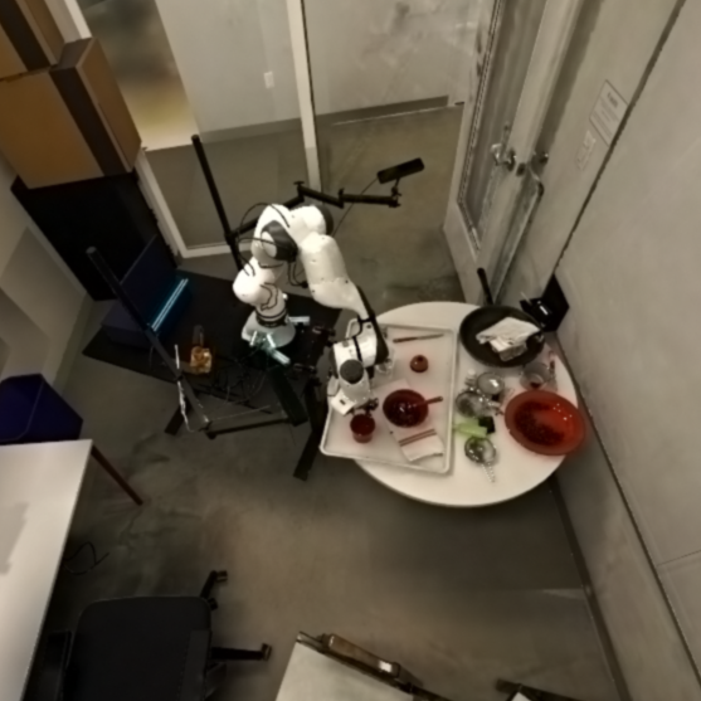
Relative to the camera, the red plate at column 560, row 409 sits at a depth of 164 cm.
In camera coordinates, the spot at column 660, row 386 has a depth of 143 cm.
The office chair at column 125, row 673 lies at roughly 131 cm from the camera.
The z-distance from the camera to the spot at column 349, row 418 is 164 cm.
In this image, the depth of the black frying pan at column 472, row 345 is roughly 183 cm.
In camera coordinates, the spot at column 483, row 476 has a depth of 149 cm.
Along the camera's viewing axis, the spot at column 700, row 350 is 128 cm out.
From the lens, the spot at column 249, row 637 is about 177 cm away.
